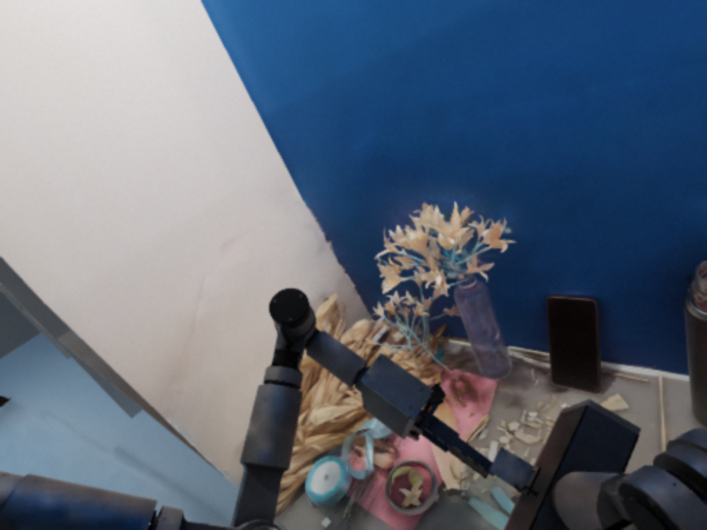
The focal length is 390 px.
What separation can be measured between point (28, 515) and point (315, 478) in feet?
1.62

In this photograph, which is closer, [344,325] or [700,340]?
[700,340]

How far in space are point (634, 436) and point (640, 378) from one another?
1.345ft

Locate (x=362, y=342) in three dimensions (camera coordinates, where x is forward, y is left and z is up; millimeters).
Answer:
(888, -20, -177)

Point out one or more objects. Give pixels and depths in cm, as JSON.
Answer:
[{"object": "translucent bottle", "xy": [482, 344], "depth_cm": 73.3}, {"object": "black phone", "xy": [565, 360], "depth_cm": 68.4}, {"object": "flower branch", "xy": [452, 311], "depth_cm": 75.9}, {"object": "grey ring", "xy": [399, 509], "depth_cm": 62.0}, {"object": "pink paper sheet", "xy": [486, 396], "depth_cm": 74.6}, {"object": "dried flower bouquet", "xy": [403, 238], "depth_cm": 64.4}]

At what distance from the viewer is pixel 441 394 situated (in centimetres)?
52.7

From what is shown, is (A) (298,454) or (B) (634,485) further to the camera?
(A) (298,454)

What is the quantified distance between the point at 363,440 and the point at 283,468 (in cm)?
30.3

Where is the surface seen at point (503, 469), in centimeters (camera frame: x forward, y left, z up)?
(38.7, -14.9, -20.3)

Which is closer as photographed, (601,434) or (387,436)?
(601,434)

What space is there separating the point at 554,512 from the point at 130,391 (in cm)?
146.1

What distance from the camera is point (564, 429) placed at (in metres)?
0.36

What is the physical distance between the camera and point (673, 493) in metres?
0.18

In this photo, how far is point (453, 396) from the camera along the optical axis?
30.25 inches

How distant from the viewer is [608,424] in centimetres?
32.9

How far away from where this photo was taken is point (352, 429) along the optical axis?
0.76 m

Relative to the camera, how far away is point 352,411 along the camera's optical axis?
771 millimetres

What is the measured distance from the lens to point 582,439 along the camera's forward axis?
12.86 inches
